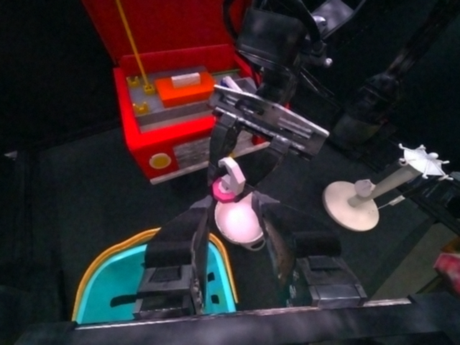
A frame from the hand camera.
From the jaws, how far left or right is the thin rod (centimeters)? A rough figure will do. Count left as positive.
16
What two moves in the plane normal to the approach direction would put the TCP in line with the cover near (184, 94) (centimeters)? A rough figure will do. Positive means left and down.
8, -8
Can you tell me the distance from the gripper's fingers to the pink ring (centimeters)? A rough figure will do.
6
